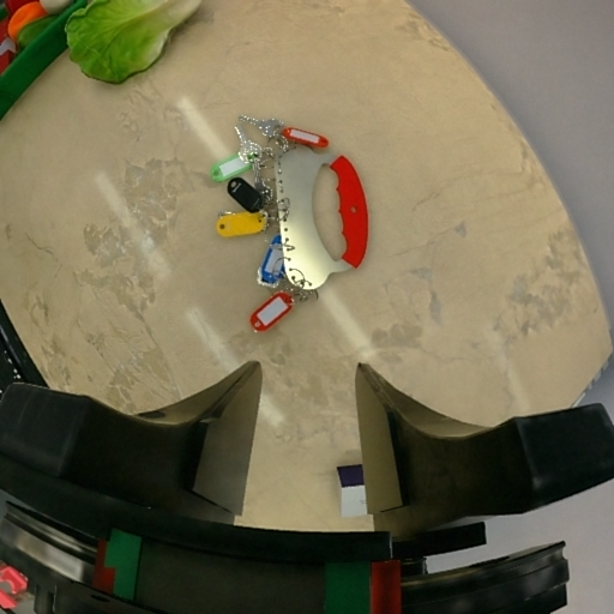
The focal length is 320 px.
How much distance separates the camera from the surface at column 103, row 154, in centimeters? 28.9 centimeters
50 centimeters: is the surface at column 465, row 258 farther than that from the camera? no
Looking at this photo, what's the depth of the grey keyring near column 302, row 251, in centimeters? 30.7 centimeters
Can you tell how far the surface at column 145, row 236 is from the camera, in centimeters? 30.3 centimeters
